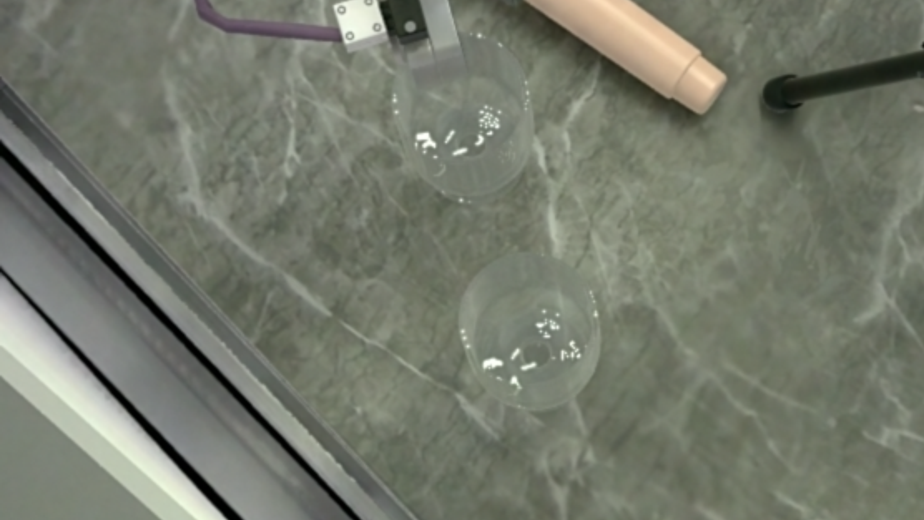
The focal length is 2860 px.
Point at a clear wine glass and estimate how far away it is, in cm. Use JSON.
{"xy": [525, 319], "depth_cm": 145.9}
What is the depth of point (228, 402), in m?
1.53
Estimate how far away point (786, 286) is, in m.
1.50
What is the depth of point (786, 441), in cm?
148.9
